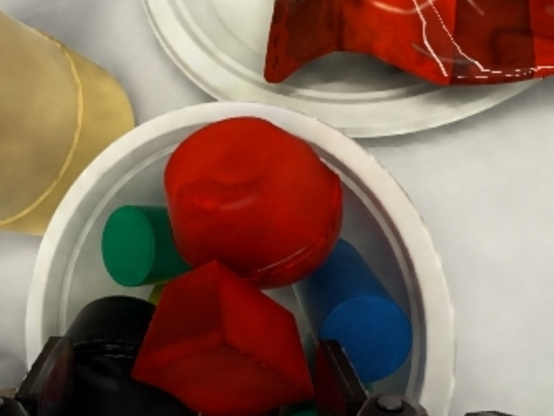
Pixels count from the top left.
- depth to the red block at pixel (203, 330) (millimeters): 178
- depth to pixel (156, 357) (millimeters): 186
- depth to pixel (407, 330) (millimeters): 201
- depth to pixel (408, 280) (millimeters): 205
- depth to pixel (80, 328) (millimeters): 205
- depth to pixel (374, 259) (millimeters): 247
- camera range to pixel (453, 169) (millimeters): 256
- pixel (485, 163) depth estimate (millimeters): 253
